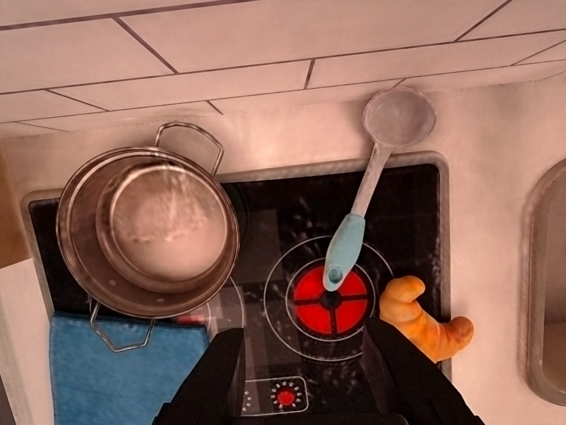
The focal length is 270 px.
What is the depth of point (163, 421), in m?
0.072
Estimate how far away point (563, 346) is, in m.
0.235
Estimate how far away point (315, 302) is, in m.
0.185
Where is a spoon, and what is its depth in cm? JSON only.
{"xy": [413, 125], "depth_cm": 16.5}
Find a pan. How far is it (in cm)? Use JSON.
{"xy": [172, 218], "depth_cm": 17.5}
